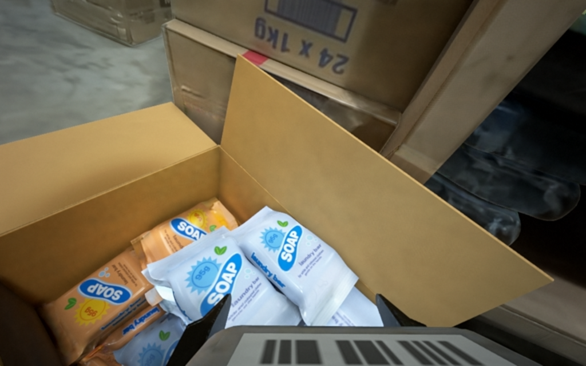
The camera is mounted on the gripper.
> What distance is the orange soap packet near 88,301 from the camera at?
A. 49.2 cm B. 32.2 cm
B.
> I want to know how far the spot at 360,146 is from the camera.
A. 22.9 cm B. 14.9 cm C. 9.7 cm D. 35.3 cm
A.
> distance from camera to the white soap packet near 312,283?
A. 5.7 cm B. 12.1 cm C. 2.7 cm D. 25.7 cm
D.
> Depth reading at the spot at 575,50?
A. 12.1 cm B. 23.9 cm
B.
